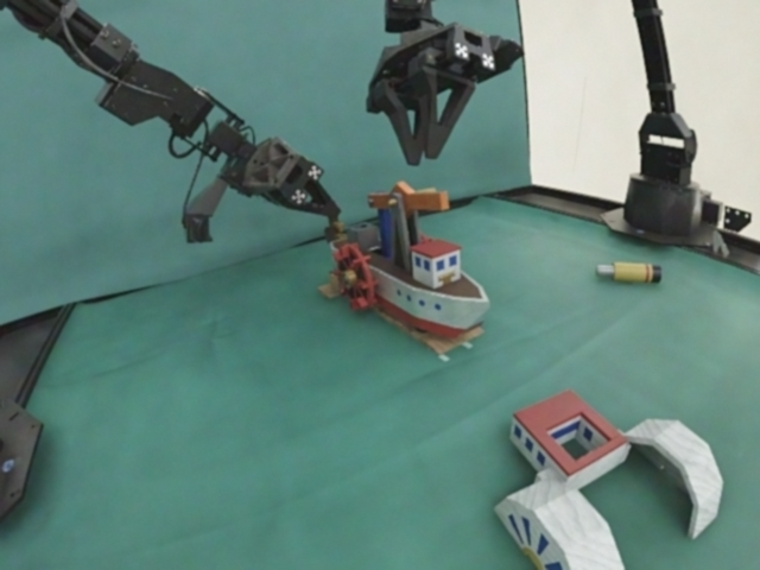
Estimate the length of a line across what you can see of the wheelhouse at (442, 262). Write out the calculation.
Actual span ≈ 4.0 cm
Edges: (413, 266), (459, 260)
Apparent span = √((459 - 413)² + (266 - 260)²) = 46 px
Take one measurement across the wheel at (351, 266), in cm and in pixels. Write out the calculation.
Actual span ≈ 6.5 cm
Edges: (344, 244), (366, 308)
Apparent span = √((366 - 344)² + (308 - 244)²) = 68 px
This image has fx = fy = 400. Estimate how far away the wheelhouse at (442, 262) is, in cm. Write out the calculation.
Distance = focal length × actual span / apparent span = 400 × 4.0 / 46 = 34.8 cm
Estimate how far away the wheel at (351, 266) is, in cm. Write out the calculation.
Distance = focal length × actual span / apparent span = 400 × 6.5 / 68 = 38.2 cm
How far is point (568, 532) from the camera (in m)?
0.130
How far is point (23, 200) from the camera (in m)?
0.413
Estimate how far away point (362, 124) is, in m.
0.648
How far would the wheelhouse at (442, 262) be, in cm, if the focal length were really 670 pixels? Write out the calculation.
Distance = focal length × actual span / apparent span = 670 × 4.0 / 46 = 58.3 cm
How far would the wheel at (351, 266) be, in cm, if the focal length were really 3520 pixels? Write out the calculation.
Distance = focal length × actual span / apparent span = 3520 × 6.5 / 68 = 336.5 cm
